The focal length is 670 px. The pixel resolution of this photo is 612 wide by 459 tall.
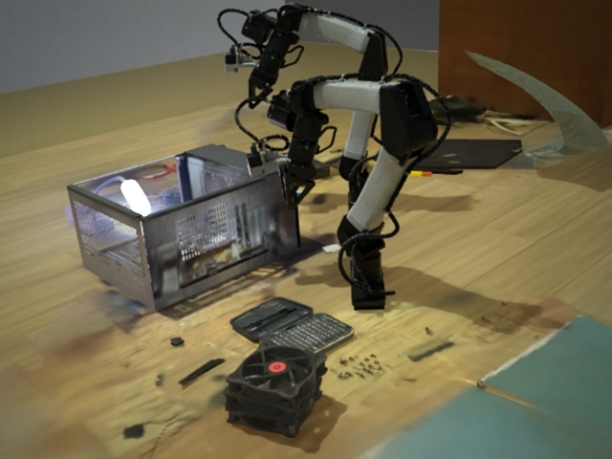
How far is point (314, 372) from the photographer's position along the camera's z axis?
103.6 cm

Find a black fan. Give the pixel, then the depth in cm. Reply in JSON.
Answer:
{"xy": [279, 364], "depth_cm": 105.9}

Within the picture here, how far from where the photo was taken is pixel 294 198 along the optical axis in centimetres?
161.3

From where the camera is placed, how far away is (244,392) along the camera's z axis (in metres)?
1.037

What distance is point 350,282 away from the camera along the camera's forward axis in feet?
4.380

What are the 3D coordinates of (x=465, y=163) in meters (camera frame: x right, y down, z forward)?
(0.511, -0.210, 2.159)

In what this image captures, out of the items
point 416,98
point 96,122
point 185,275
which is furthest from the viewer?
point 96,122

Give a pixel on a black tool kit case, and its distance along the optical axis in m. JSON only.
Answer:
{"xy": [326, 333], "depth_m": 1.261}

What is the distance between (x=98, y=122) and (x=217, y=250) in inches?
73.84

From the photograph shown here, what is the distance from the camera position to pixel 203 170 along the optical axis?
5.590 feet

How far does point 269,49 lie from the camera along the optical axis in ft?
5.695

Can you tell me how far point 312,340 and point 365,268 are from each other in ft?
0.742

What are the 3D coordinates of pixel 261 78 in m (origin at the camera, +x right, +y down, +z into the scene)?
(-0.114, -0.386, 1.724)

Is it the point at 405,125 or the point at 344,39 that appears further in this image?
the point at 344,39

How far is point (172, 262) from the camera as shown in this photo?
1.412 metres

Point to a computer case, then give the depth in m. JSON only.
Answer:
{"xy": [228, 206], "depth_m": 1.479}

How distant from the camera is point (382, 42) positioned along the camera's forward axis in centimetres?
170.9

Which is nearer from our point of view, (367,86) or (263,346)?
(263,346)

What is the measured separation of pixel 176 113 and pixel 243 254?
182.4 centimetres

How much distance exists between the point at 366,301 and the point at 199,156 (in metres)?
0.626
